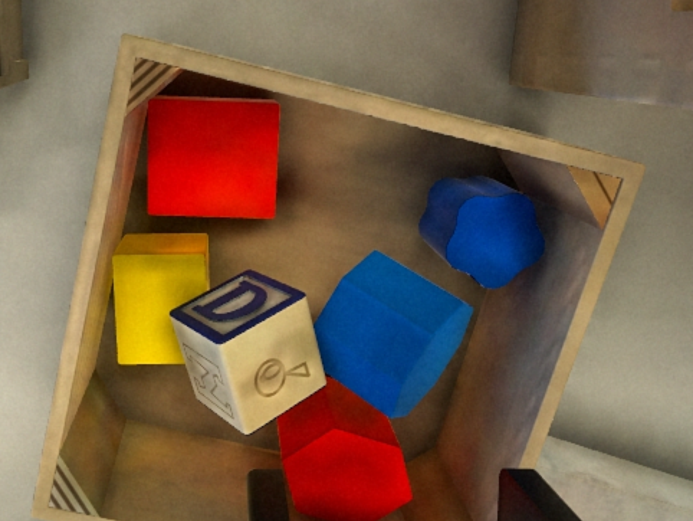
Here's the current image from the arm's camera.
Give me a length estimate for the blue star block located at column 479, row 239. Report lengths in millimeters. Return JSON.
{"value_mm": 41}
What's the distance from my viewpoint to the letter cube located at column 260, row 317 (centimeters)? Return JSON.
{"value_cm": 20}
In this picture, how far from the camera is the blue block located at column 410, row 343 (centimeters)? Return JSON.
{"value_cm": 20}
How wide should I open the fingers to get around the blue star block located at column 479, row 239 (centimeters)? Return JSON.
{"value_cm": 3}
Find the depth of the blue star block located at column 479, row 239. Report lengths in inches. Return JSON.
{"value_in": 9}
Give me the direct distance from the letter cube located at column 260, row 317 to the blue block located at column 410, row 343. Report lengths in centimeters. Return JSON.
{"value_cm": 4}
